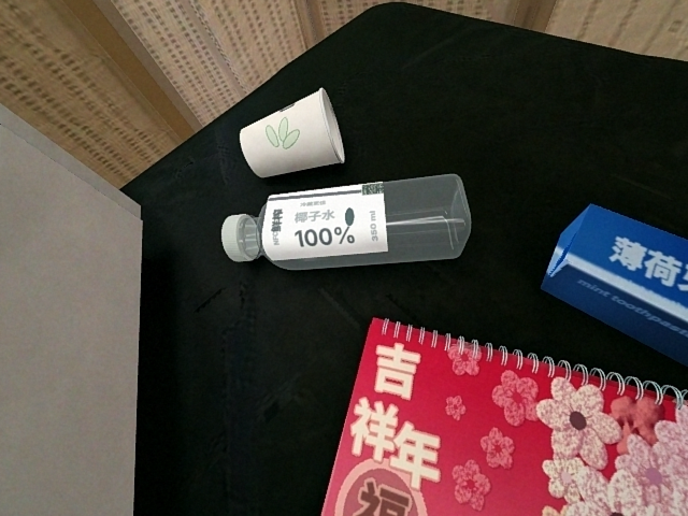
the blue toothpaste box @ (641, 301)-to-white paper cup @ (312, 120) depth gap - 8.5 centimetres
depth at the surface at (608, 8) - 49.8 centimetres
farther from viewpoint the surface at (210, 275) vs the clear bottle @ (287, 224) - the surface at (210, 275)
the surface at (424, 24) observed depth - 37.4 centimetres
